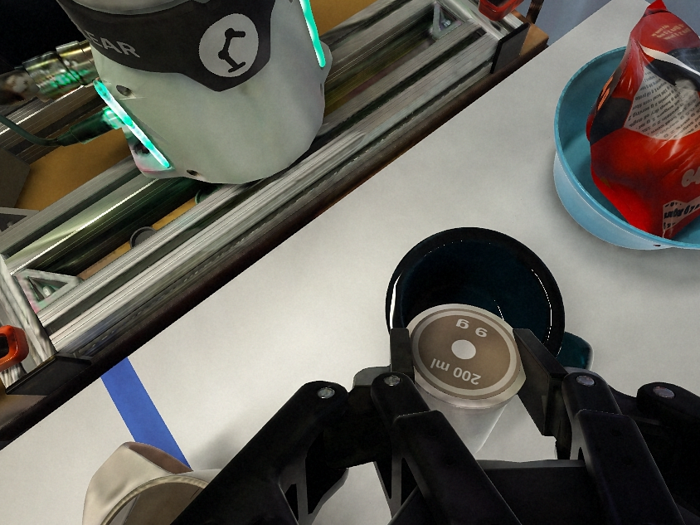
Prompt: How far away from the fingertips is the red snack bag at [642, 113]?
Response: 226 mm

